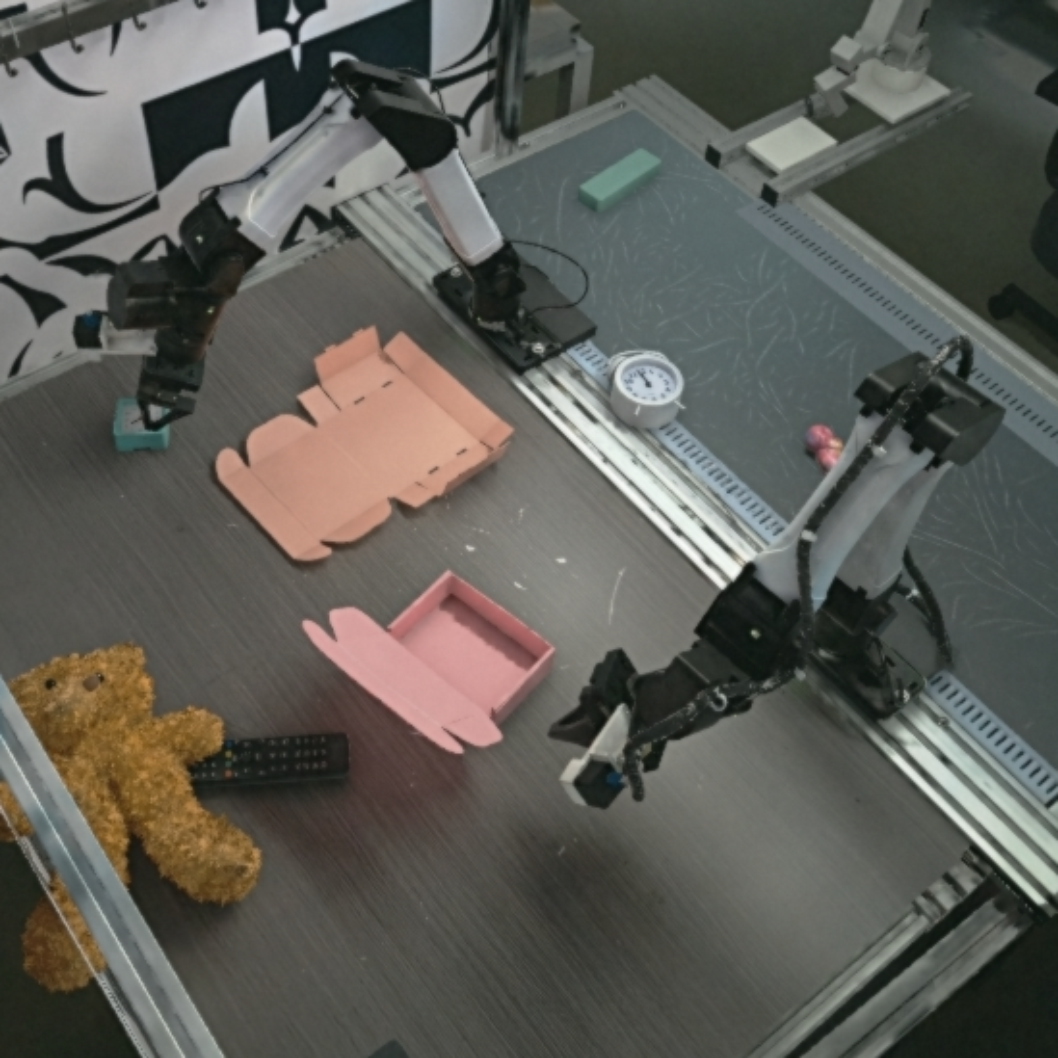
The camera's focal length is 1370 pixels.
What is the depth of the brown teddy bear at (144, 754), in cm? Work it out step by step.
Real size ≈ 28.7 cm
Edge pixels: (86, 655), (230, 901)
Size in pixels = √((230 − 86)² + (901 − 655)²) = 285 px
Distance from the camera = focal length × real size / size in pixels = 1370 × 28.7 / 285 = 138.0 cm
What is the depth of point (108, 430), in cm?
166.5
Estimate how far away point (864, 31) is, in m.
1.977
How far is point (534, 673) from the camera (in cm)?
143.1
